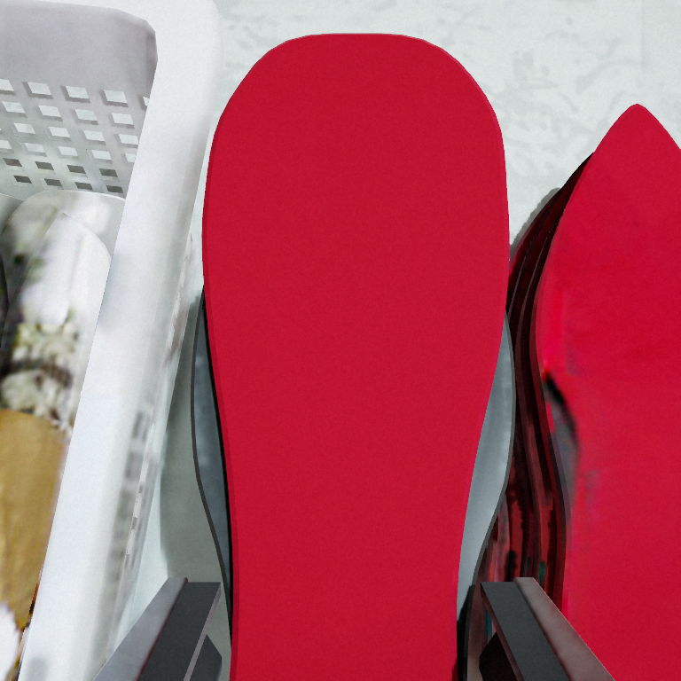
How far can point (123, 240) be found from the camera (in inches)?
9.24

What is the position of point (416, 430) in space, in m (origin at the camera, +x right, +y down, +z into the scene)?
(0.018, 0.021, 0.182)

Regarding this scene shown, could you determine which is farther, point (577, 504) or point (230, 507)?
point (577, 504)

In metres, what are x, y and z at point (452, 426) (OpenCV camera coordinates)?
(0.026, 0.020, 0.183)

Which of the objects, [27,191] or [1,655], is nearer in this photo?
[1,655]

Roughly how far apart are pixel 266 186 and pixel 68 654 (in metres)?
0.130

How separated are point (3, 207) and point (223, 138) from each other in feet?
0.583

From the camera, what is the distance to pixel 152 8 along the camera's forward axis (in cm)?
26.0

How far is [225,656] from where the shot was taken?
0.336 metres

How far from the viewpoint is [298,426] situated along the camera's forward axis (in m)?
0.182

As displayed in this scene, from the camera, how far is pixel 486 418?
192 millimetres

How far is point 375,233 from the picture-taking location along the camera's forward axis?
196 mm

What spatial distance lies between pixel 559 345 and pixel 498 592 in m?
0.142

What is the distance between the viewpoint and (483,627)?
0.317 meters

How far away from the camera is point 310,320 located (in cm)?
19.0

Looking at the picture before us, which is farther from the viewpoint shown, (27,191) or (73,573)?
(27,191)

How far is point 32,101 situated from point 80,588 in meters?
0.199
